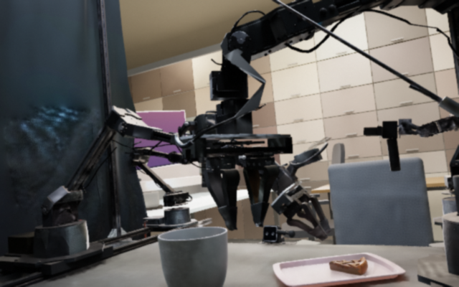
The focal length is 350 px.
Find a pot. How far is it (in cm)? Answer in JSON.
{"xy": [204, 255], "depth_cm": 56.1}
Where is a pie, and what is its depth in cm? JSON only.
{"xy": [354, 270], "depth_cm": 63.6}
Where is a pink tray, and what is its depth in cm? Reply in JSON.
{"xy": [309, 273], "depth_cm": 67.6}
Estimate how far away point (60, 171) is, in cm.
118.5
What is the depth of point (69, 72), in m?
1.231
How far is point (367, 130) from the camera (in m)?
1.018
